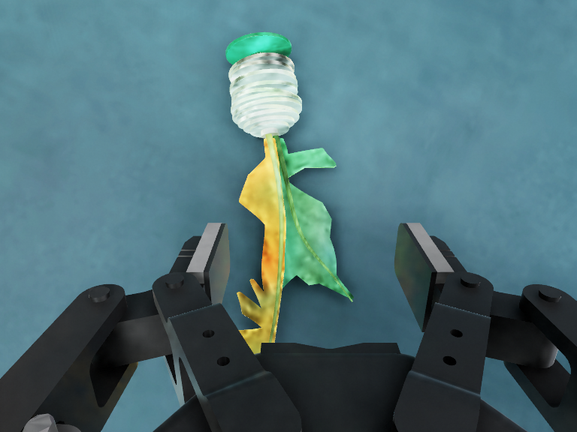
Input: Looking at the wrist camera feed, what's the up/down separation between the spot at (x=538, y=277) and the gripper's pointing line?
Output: The up/down offset of the spot at (x=538, y=277) from the tool axis, in the gripper frame, is 5.7 cm down.
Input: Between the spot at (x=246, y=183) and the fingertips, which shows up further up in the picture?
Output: The spot at (x=246, y=183) is further up in the picture.
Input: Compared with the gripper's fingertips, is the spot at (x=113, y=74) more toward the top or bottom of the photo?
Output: The spot at (x=113, y=74) is nearer the top of the photo than the gripper's fingertips.
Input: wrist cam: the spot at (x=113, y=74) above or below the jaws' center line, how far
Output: The tool-frame vertical offset from the gripper line to the spot at (x=113, y=74) comes out to 5.1 cm up.
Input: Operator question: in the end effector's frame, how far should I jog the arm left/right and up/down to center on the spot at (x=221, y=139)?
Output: To line the gripper up with the spot at (x=221, y=139) in its own frame, it should move 4.9 cm to the left and 1.7 cm up.
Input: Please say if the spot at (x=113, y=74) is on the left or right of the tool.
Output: The side of the gripper that the spot at (x=113, y=74) is on is the left.
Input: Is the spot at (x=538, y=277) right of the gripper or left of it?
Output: For alignment with the spot at (x=538, y=277), the direction of travel is right.
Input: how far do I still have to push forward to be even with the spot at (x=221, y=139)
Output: The approach-axis offset between the TCP and the spot at (x=221, y=139) is 10.0 cm.
